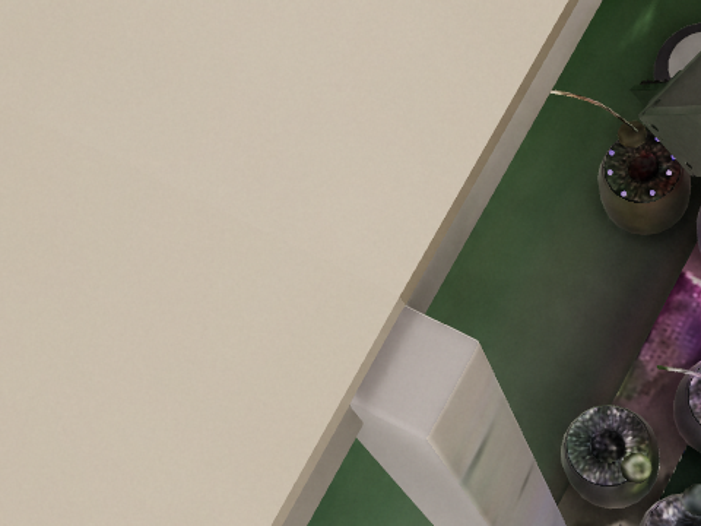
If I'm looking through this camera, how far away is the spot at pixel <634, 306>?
0.929 m
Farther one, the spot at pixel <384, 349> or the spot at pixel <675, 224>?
The spot at pixel <675, 224>
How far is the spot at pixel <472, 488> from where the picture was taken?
0.526 m
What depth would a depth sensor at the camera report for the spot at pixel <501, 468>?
0.551 m
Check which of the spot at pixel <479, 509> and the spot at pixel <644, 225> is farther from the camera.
The spot at pixel <644, 225>
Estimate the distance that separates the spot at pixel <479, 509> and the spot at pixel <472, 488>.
0.026 m
